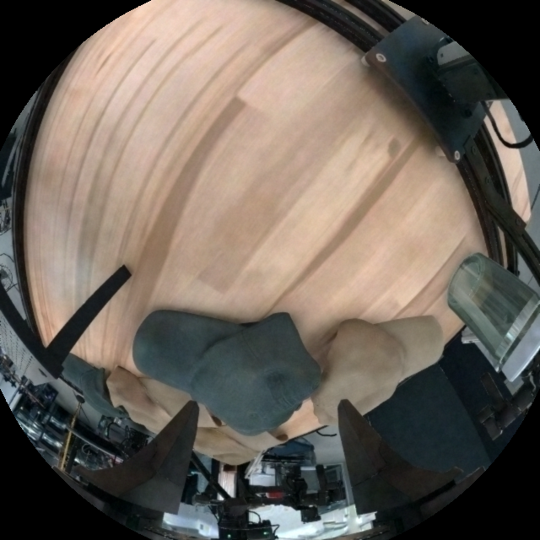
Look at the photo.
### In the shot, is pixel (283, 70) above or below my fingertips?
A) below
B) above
B

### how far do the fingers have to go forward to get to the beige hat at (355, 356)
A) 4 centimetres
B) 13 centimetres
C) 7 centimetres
C

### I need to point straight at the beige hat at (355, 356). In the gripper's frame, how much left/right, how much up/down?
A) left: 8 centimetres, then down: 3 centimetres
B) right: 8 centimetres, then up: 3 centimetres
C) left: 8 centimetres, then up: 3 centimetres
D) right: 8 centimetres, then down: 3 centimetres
D

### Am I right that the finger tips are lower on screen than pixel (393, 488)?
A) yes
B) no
B

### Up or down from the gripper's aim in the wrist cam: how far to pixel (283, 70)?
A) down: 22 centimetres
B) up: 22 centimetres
B

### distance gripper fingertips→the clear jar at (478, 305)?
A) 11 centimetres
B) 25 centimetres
B

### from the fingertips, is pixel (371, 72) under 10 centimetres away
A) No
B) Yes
A

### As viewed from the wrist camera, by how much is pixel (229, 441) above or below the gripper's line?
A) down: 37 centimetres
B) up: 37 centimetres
A

